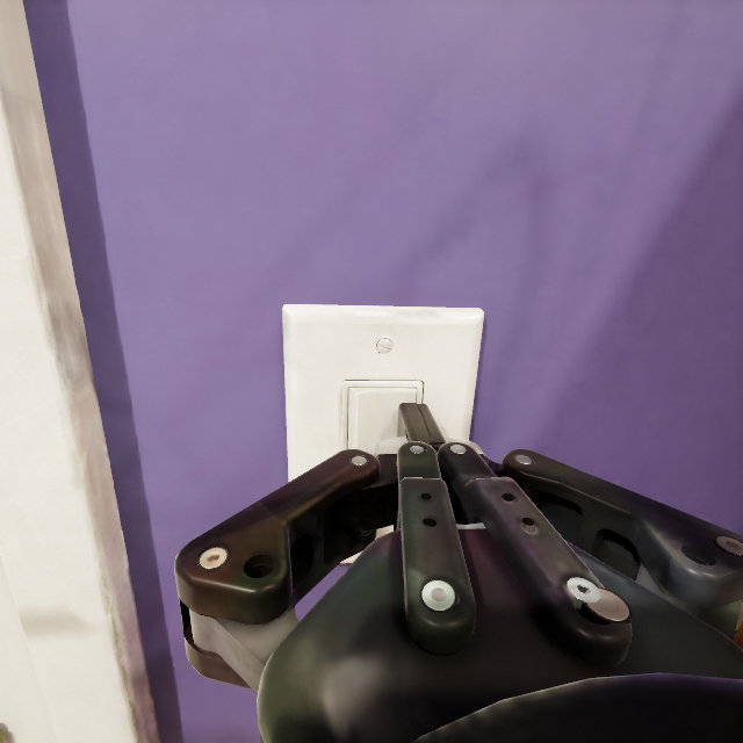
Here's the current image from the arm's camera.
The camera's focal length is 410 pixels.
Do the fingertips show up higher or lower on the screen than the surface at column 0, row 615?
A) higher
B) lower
A
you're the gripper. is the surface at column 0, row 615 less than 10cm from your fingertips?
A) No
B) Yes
A
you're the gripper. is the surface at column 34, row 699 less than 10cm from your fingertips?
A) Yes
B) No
B
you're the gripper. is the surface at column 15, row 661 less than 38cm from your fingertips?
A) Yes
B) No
A
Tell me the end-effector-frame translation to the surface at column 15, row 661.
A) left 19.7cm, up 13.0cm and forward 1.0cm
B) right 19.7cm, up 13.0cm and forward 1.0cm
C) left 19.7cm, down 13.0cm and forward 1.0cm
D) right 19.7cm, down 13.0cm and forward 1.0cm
C
